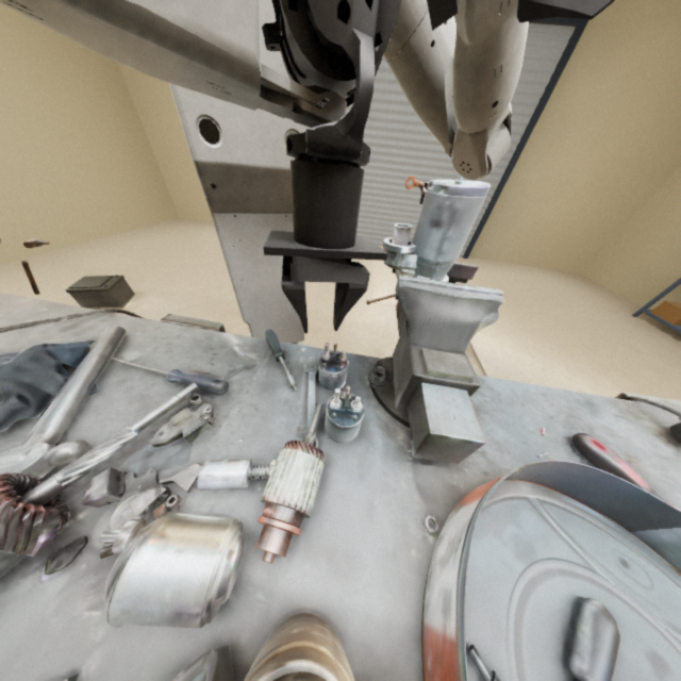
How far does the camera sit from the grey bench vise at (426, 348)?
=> about 0.288 metres
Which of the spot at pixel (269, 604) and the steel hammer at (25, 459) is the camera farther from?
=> the steel hammer at (25, 459)
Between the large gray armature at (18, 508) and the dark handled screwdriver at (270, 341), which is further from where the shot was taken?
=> the dark handled screwdriver
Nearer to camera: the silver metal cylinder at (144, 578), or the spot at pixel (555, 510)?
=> the silver metal cylinder at (144, 578)
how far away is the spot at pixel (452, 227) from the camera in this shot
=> about 0.261 metres
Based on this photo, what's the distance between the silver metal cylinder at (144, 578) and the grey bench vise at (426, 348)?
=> about 0.339 metres
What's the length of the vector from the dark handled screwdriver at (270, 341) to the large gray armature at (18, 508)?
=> about 0.292 metres
